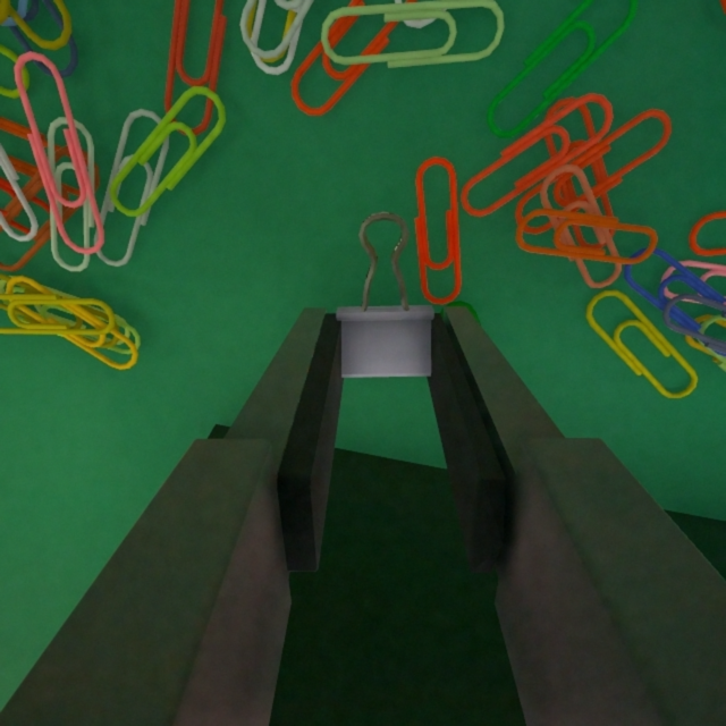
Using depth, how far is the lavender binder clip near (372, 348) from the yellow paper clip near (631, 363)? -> 5.8 centimeters
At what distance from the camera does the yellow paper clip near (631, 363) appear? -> 9.5 centimeters
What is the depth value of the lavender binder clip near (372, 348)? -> 7.7 centimeters
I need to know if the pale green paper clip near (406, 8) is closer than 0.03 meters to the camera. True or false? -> false
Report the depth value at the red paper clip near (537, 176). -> 7.9 centimeters
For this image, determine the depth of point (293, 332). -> 7.0 centimeters
